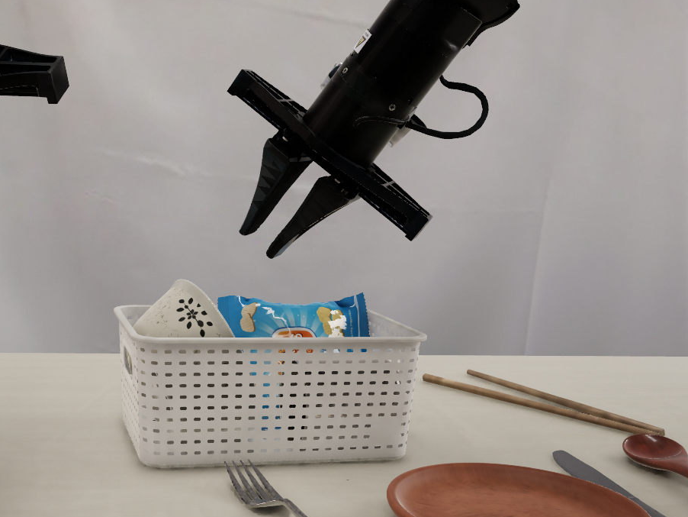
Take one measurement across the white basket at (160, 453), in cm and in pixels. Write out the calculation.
Physical span ≈ 21.1 cm
Opposite edges: (122, 385), (413, 390)
Apparent span = √((413 - 122)² + (390 - 385)²) = 291 px
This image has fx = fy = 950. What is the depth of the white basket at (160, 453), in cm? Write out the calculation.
Distance from the camera = focal length × physical span / apparent span = 950 × 21.1 / 291 = 68.9 cm
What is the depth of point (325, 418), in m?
0.67
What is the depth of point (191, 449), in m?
0.65
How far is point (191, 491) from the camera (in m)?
0.60
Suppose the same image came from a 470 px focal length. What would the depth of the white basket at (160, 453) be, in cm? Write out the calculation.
Distance from the camera = focal length × physical span / apparent span = 470 × 21.1 / 291 = 34.1 cm
